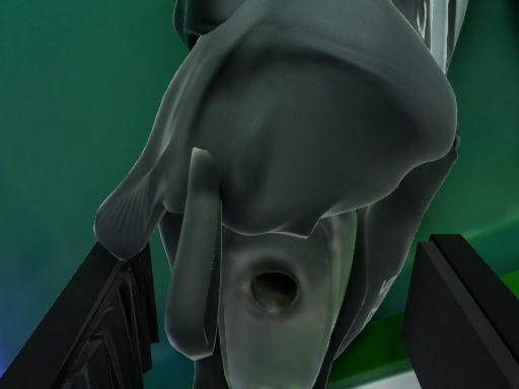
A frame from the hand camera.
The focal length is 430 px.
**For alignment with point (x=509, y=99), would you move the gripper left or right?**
Right, no doubt.

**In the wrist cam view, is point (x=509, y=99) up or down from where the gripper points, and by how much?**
Around 0.027 meters up, I think.

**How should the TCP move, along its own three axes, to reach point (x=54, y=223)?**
Shift 0.104 meters left, 0.040 meters down and 0.102 meters forward.

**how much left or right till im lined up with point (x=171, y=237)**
0.028 meters left, more or less.

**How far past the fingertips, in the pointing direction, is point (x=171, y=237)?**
Close to 0.020 meters.

